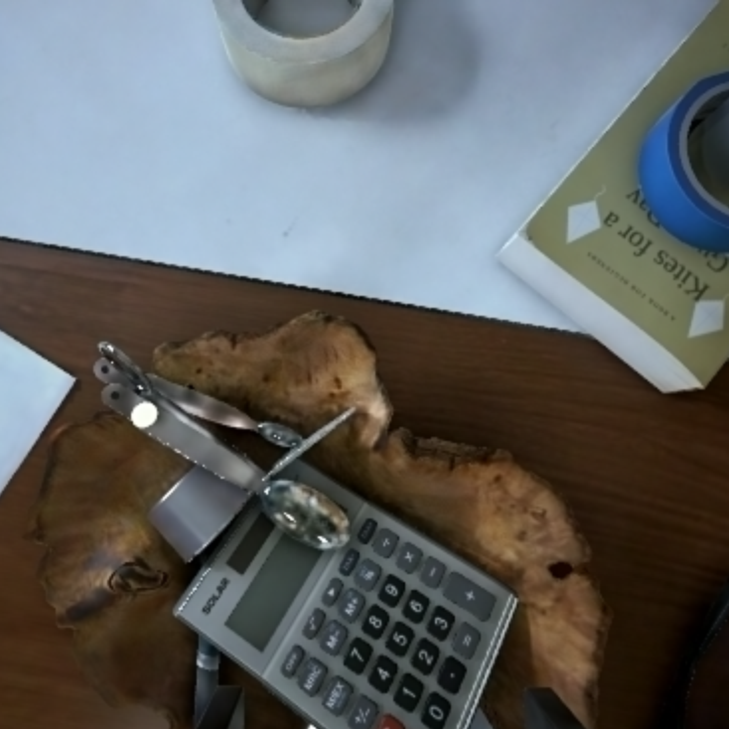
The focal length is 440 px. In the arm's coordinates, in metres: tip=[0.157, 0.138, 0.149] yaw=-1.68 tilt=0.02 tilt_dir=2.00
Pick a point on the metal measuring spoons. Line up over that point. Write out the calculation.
Metal measuring spoons: pixel (304, 525)
Going straight down, the gripper lands at: (363, 583)
Error right in the image ≈ -0.031 m
Error up in the image ≈ 0.031 m
Image right, in the arm's axes = (cos(yaw), sin(yaw)) = (cos(-1.68), sin(-1.68)) = (-0.109, -0.994)
Image up, in the arm's axes = (-sin(yaw), cos(yaw)) = (0.994, -0.109)
Move = error right * image right + error up * image up = -0.031 * (-0.109, -0.994) + 0.031 * (0.994, -0.109) = (0.034, 0.027) m
Goal = tip + move = (0.157, 0.138) + (0.034, 0.027) = (0.191, 0.165) m
Length of the move = sqrt(0.034^2 + 0.027^2) = 0.043 m
Lined up to begin with (within 0.02 m)? 0.043 >= 0.02, so no
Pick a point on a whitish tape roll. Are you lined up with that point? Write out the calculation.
Whitish tape roll: pixel (298, 82)
Going straight down, the gripper lands at: (363, 583)
Error right in the image ≈ -0.039 m
Error up in the image ≈ 0.300 m
Image right, in the arm's axes = (cos(yaw), sin(yaw)) = (cos(-1.68), sin(-1.68)) = (-0.109, -0.994)
Image up, in the arm's axes = (-sin(yaw), cos(yaw)) = (0.994, -0.109)
Move = error right * image right + error up * image up = -0.039 * (-0.109, -0.994) + 0.300 * (0.994, -0.109) = (0.302, 0.006) m
Goal = tip + move = (0.157, 0.138) + (0.302, 0.006) = (0.459, 0.144) m
Length of the move = sqrt(0.302^2 + 0.006^2) = 0.302 m
Lined up (within 0.02 m)? 0.302 >= 0.02, so no
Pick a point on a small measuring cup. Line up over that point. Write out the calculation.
Small measuring cup: pixel (199, 495)
Going straight down, the gripper lands at: (363, 583)
Error right in the image ≈ -0.081 m
Error up in the image ≈ 0.046 m
Image right, in the arm's axes = (cos(yaw), sin(yaw)) = (cos(-1.68), sin(-1.68)) = (-0.109, -0.994)
Image up, in the arm's axes = (-sin(yaw), cos(yaw)) = (0.994, -0.109)
Move = error right * image right + error up * image up = -0.081 * (-0.109, -0.994) + 0.046 * (0.994, -0.109) = (0.055, 0.075) m
Goal = tip + move = (0.157, 0.138) + (0.055, 0.075) = (0.212, 0.213) m
Length of the move = sqrt(0.055^2 + 0.075^2) = 0.093 m
Lined up to begin with (within 0.02 m)? 0.093 >= 0.02, so no
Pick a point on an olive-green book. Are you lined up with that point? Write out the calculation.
Olive-green book: pixel (590, 249)
Going straight down, the gripper lands at: (363, 583)
Error right in the image ≈ 0.133 m
Error up in the image ≈ 0.184 m
Image right, in the arm's axes = (cos(yaw), sin(yaw)) = (cos(-1.68), sin(-1.68)) = (-0.109, -0.994)
Image up, in the arm's axes = (-sin(yaw), cos(yaw)) = (0.994, -0.109)
Move = error right * image right + error up * image up = 0.133 * (-0.109, -0.994) + 0.184 * (0.994, -0.109) = (0.168, -0.152) m
Goal = tip + move = (0.157, 0.138) + (0.168, -0.152) = (0.325, -0.014) m
Length of the move = sqrt(0.168^2 + (-0.152)^2) = 0.227 m
Lined up (within 0.02 m)? 0.227 >= 0.02, so no
